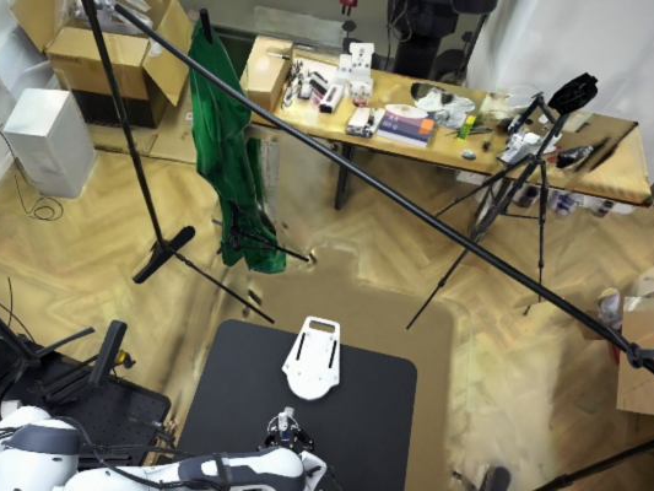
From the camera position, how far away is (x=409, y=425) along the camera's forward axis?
1.659 metres

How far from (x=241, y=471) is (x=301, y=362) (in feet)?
2.625

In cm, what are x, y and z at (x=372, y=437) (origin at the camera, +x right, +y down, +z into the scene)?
(14.0, 59.4, 162.9)

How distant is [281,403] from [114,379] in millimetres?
510

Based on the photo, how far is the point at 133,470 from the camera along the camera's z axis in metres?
0.847

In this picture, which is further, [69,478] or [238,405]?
[238,405]

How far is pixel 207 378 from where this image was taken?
5.522ft

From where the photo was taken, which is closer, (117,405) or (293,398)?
(117,405)

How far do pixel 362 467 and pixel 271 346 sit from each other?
0.471 m

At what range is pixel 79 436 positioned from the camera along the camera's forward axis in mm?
859

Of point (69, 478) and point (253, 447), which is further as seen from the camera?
point (253, 447)

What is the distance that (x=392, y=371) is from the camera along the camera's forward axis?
1.749 metres

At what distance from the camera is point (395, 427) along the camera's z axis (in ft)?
5.416

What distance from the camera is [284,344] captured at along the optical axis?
5.799ft

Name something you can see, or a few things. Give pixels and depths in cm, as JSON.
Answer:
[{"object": "white plate", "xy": [314, 352], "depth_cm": 173.7}]

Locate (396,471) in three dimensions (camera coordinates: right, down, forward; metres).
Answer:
(0.209, 0.679, 1.581)

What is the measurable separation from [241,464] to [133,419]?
0.700 metres

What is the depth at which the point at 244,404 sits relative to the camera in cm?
164.9
